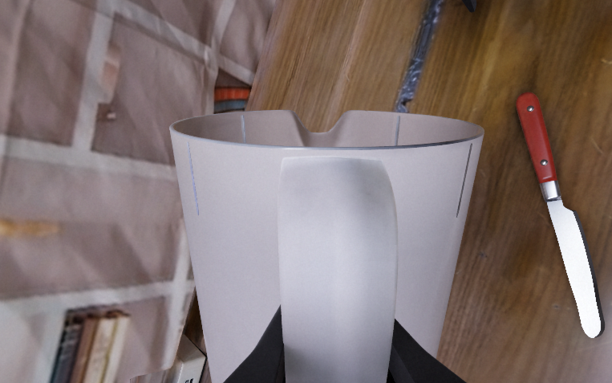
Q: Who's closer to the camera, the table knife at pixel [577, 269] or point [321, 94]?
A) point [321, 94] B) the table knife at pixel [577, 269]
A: B
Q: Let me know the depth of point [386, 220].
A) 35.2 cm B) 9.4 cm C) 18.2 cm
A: B
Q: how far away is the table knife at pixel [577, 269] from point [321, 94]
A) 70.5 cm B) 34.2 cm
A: B
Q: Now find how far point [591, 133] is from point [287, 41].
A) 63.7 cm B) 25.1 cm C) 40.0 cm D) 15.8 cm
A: C
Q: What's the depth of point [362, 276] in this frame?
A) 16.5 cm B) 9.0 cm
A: B
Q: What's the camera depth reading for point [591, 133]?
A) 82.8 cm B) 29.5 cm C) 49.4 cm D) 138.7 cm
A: B
